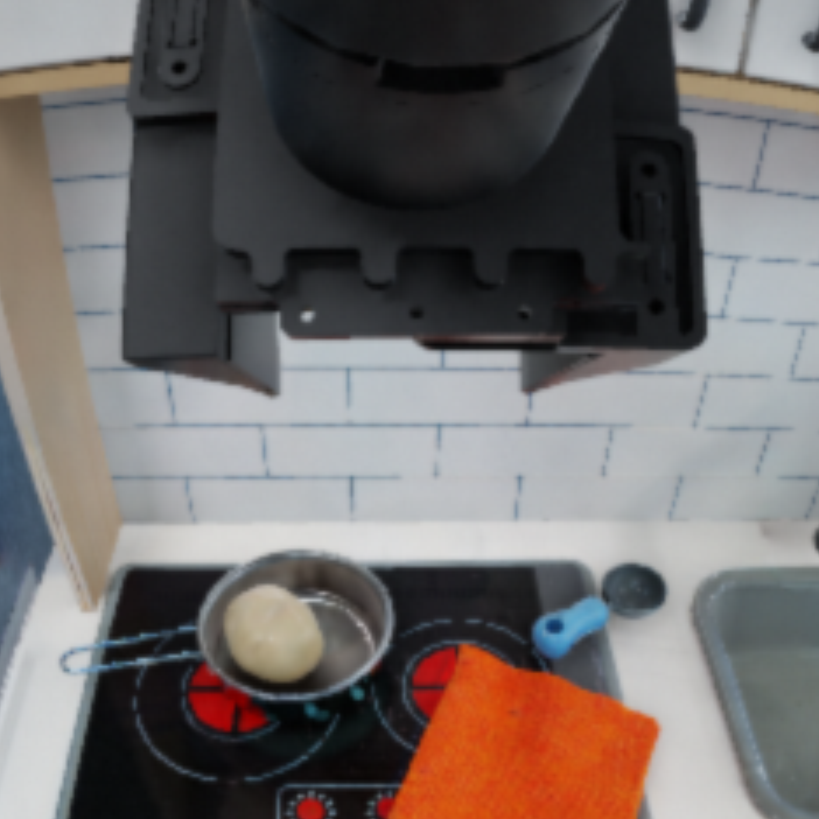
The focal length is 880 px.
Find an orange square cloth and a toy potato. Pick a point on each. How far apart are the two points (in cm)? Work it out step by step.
Orange square cloth: pixel (572, 813), depth ≈ 38.7 cm
Toy potato: pixel (257, 642), depth ≈ 40.9 cm
Difference across the image ≈ 16.6 cm
Depth difference = 40.9 - 38.7 = 2.2 cm
Straight-line distance = √(difference across the image² + depth difference²) = √(16.6² + 2.2²) = 16.7 cm
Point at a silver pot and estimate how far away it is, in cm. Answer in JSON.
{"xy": [358, 628], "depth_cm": 46.2}
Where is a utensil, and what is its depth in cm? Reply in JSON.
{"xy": [624, 579], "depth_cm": 50.1}
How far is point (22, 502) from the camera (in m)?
0.627
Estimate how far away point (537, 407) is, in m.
0.487
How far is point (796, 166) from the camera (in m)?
0.396
